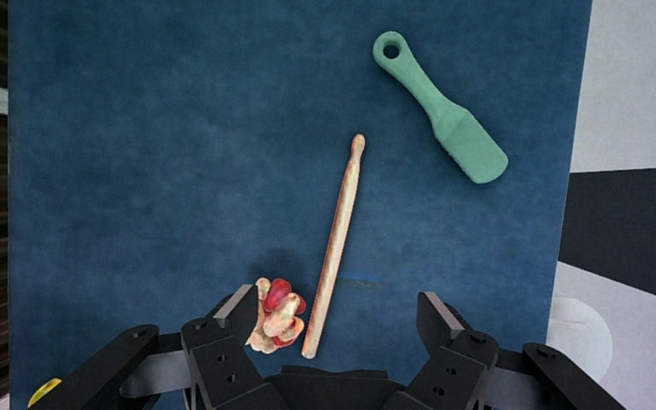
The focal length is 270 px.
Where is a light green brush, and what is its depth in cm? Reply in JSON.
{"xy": [459, 140], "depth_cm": 24.7}
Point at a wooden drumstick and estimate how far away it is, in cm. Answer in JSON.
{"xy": [342, 227], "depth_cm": 26.7}
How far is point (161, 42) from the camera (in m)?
0.28
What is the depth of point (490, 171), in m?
0.25
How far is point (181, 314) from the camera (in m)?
0.30
